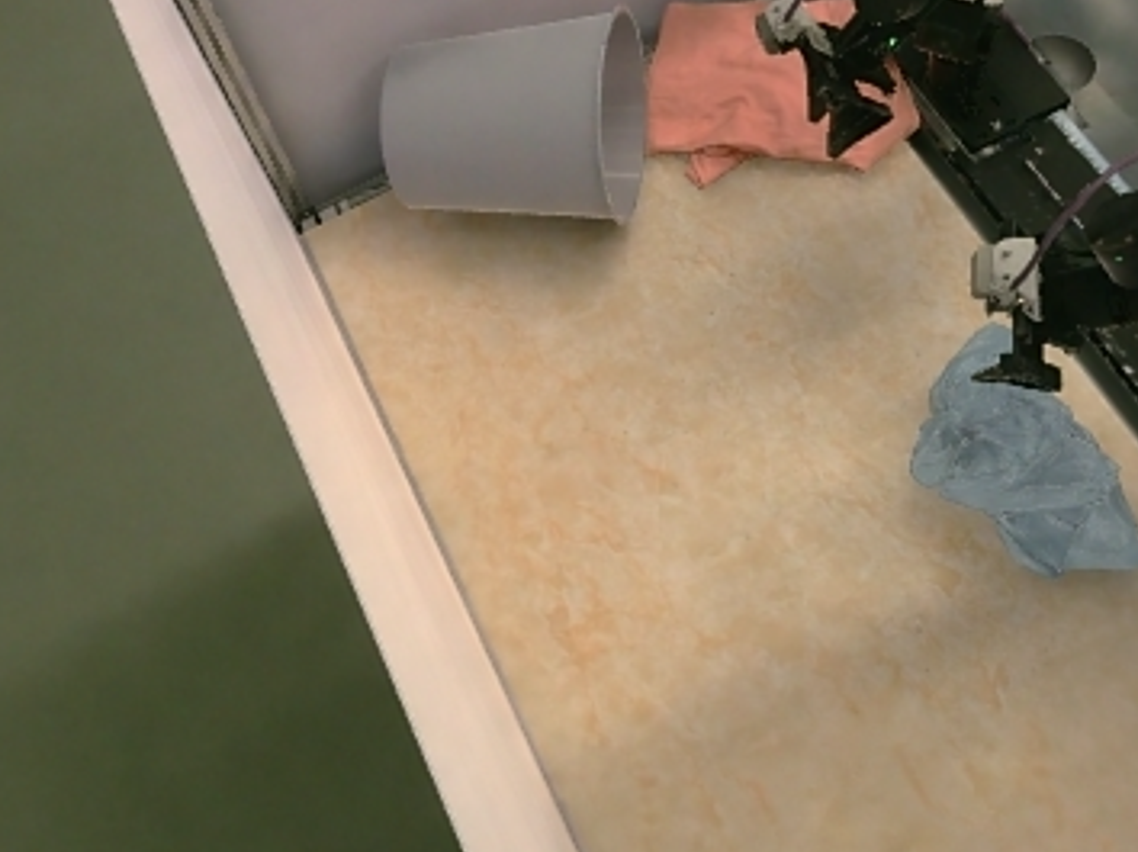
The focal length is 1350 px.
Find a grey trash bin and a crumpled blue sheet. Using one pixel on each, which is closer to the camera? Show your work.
Grey trash bin: pixel (506, 120), depth ≈ 154.0 cm
Crumpled blue sheet: pixel (1004, 458), depth ≈ 136.9 cm
Comparison: 136.9 < 154.0
Closer to the camera: crumpled blue sheet
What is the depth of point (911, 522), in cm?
144.3
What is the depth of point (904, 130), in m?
1.62
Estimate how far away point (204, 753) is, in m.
2.36
